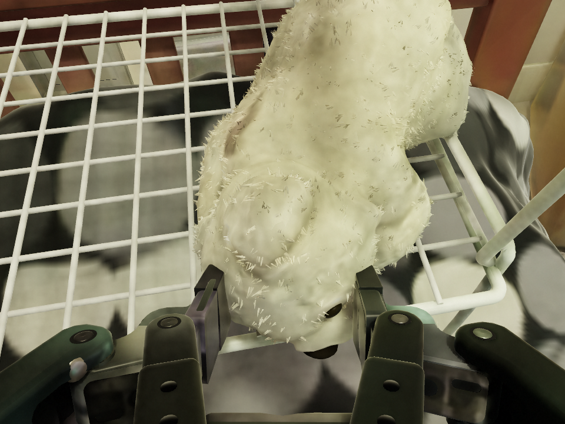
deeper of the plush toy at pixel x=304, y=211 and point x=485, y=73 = point x=485, y=73
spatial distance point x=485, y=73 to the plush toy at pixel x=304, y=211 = 21 inches
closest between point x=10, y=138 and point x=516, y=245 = point x=10, y=138
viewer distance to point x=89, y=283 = 15 inches
